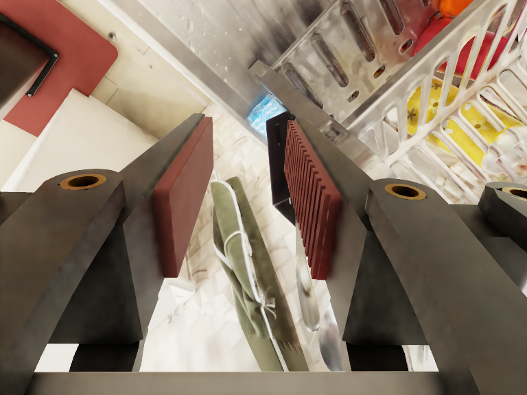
* **lateral correction for the metal utensil seen at (314, 321):** right
* **lateral correction for the rack seen at (415, 23):** right
* **fingertip offset to point (428, 50):** 13 centimeters right, 3 centimeters up and 12 centimeters forward
* **alignment offset from the gripper axis to point (506, 63):** 27 centimeters right and 2 centimeters up
* **point (493, 121) left/right from fingers:** 27 centimeters right
* **Vertical direction from the tool axis to the metal utensil seen at (314, 321) in wrist view:** down
